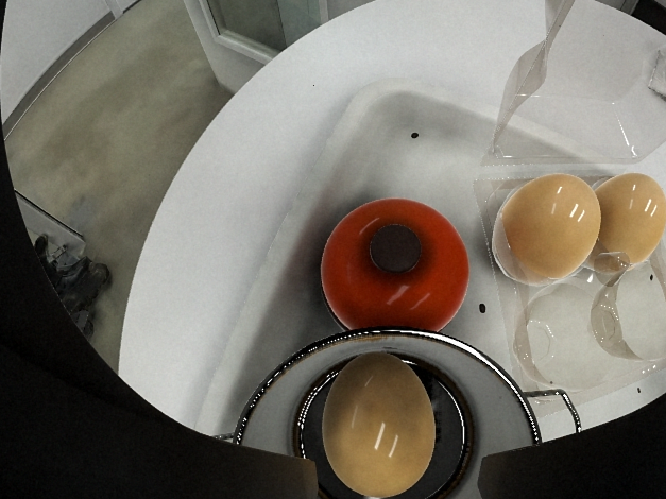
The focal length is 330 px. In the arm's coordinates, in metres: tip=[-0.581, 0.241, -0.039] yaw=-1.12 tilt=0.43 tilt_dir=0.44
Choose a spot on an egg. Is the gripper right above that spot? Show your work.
Egg: at (379, 396)
Going straight down, the gripper lands at: (394, 455)
Error right in the image ≈ -0.006 m
Error up in the image ≈ 0.022 m
Image right, in the arm's axes = (cos(yaw), sin(yaw)) = (cos(-1.12), sin(-1.12)) = (0.436, -0.900)
Image up, in the arm's axes = (-sin(yaw), cos(yaw)) = (0.900, 0.436)
Move = error right × image right + error up × image up = -0.006 × (0.436, -0.900) + 0.022 × (0.900, 0.436) = (0.017, 0.015) m
Target = tip + move = (-0.581, 0.241) + (0.017, 0.015) = (-0.564, 0.256) m
Length of the move = √(0.017² + 0.015²) = 0.023 m
Lined up (within 0.02 m)? 0.023 ≥ 0.02, so no
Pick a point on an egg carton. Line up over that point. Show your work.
Egg carton: at (590, 110)
Going straight down, the gripper lands at: (394, 455)
Error right in the image ≈ 0.101 m
Error up in the image ≈ 0.144 m
Image right, in the arm's axes = (cos(yaw), sin(yaw)) = (cos(-1.12), sin(-1.12)) = (0.436, -0.900)
Image up, in the arm's axes = (-sin(yaw), cos(yaw)) = (0.900, 0.436)
Move = error right × image right + error up × image up = 0.101 × (0.436, -0.900) + 0.144 × (0.900, 0.436) = (0.174, -0.028) m
Target = tip + move = (-0.581, 0.241) + (0.174, -0.028) = (-0.407, 0.213) m
Length of the move = √(0.174² + (-0.028)²) = 0.176 m
Lined up before the move (within 0.02 m)? 0.176 ≥ 0.02, so no
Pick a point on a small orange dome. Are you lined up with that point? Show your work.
Small orange dome: at (364, 275)
Going straight down, the gripper lands at: (394, 455)
Error right in the image ≈ -0.011 m
Error up in the image ≈ 0.066 m
Image right, in the arm's axes = (cos(yaw), sin(yaw)) = (cos(-1.12), sin(-1.12)) = (0.436, -0.900)
Image up, in the arm's axes = (-sin(yaw), cos(yaw)) = (0.900, 0.436)
Move = error right × image right + error up × image up = -0.011 × (0.436, -0.900) + 0.066 × (0.900, 0.436) = (0.055, 0.039) m
Target = tip + move = (-0.581, 0.241) + (0.055, 0.039) = (-0.526, 0.280) m
Length of the move = √(0.055² + 0.039²) = 0.067 m
Lined up (within 0.02 m)? 0.067 ≥ 0.02, so no
